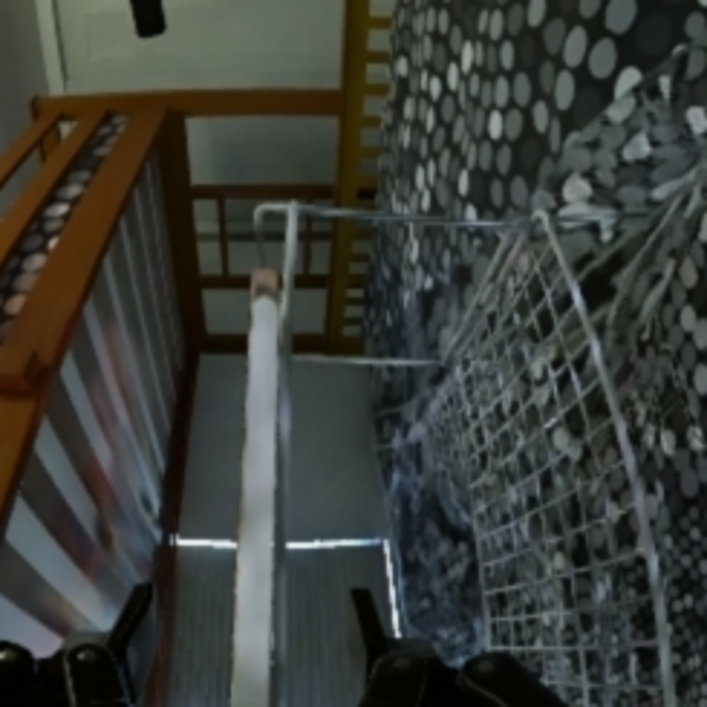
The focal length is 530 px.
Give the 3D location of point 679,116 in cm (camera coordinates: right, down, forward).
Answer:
(28.9, -18.0, 36.1)

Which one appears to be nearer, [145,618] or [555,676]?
[145,618]

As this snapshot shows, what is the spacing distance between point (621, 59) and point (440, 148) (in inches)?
23.02

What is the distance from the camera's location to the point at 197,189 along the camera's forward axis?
5.118 ft

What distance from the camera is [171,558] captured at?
141.5 cm

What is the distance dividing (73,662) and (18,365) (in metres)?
0.588

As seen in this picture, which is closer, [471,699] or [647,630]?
[471,699]

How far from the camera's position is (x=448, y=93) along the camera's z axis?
92.3 cm

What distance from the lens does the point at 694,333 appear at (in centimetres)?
36.6

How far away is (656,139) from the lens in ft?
1.280

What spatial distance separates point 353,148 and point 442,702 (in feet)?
4.990

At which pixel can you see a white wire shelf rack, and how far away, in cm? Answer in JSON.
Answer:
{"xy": [284, 388], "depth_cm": 27.0}

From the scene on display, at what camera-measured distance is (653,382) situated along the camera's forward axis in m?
0.425

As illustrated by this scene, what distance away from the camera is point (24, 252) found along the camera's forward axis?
803 mm

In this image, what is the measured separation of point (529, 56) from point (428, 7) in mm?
476

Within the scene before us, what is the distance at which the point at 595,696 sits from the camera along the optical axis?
475 mm

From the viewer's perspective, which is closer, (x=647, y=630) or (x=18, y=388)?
(x=647, y=630)

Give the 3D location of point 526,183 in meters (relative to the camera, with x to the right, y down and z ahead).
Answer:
(0.239, -0.217, 0.658)
